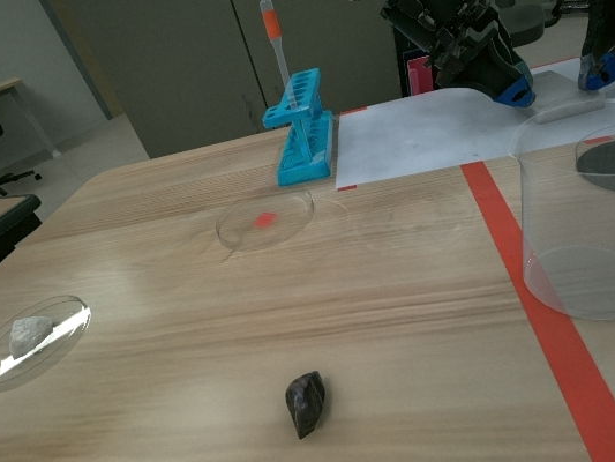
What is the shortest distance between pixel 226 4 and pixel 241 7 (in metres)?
0.04

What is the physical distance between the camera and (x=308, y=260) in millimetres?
325

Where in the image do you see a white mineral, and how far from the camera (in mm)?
(20, 344), 318 mm

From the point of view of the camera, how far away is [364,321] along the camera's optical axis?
259mm

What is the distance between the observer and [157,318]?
318 millimetres

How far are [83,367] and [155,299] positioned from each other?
0.233 feet

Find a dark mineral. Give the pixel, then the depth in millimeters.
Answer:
[310, 402], 202 millimeters

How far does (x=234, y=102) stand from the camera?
3.949 ft

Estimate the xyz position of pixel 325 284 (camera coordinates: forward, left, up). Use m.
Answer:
(0.297, -0.013, -0.039)

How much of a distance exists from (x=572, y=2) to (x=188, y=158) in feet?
1.65

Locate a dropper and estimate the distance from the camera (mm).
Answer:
[276,37], 385 mm

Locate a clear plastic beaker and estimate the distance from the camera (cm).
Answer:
[578,205], 18.1 cm

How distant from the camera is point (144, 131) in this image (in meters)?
1.29

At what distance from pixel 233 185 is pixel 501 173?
285mm

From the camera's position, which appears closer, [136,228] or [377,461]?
[377,461]

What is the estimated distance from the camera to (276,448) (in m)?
0.21

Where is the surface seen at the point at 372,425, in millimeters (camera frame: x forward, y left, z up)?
(204, -32, -98)

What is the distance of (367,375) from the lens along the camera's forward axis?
0.23 metres

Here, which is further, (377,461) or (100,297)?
(100,297)

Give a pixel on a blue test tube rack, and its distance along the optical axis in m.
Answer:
(298, 161), 0.441 m

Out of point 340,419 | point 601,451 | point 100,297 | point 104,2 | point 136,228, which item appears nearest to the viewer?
point 601,451

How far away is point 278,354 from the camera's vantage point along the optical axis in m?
0.26
